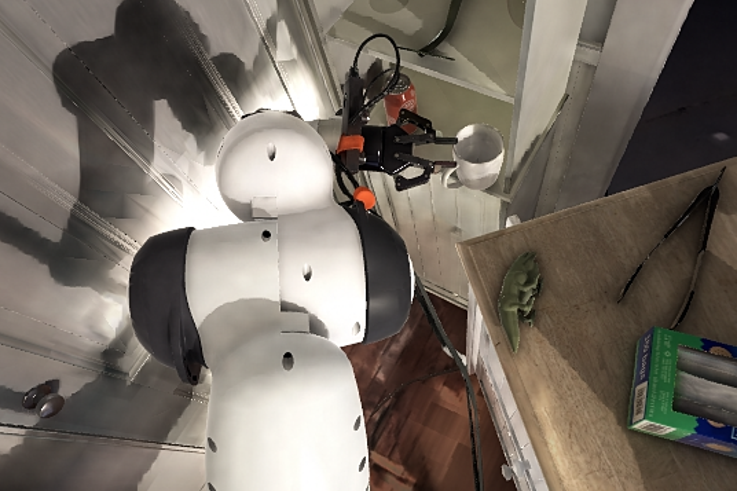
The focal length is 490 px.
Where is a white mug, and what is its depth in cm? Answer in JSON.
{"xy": [492, 151], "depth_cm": 93.7}
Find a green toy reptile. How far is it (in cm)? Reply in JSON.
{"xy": [508, 300], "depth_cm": 74.8}
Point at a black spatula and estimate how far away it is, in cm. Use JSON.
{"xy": [454, 7], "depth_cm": 78.9}
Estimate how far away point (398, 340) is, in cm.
171.1
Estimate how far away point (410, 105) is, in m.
0.959
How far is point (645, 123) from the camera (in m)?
2.020
